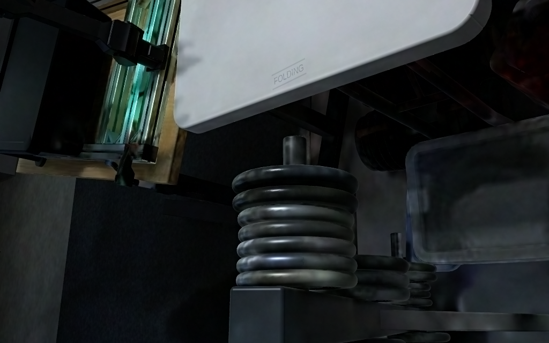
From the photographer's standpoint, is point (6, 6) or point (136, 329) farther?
point (136, 329)

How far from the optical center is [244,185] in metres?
0.53

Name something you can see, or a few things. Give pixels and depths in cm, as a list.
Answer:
- barbell plate [400,280]: 69.7 cm
- weight plates [295,261]: 48.2 cm

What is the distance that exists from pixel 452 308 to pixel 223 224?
1003 mm

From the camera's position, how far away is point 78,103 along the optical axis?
4.810 feet

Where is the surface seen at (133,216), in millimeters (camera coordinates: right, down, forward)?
(-699, 222, 2643)

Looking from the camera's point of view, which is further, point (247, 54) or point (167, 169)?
point (167, 169)

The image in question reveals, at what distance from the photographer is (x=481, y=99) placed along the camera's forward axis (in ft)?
4.36

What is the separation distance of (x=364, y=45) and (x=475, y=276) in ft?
3.06

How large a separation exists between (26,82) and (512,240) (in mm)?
1312

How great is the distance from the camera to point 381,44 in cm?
72.8

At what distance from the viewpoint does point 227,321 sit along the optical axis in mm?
2041

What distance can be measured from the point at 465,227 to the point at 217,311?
1.24 m

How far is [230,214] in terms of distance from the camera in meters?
2.03

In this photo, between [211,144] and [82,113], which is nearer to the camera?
[82,113]

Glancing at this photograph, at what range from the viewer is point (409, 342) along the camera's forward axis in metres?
1.14

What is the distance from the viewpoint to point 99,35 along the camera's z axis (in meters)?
1.17

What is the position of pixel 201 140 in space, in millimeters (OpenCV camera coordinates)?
(-329, -139, 2394)
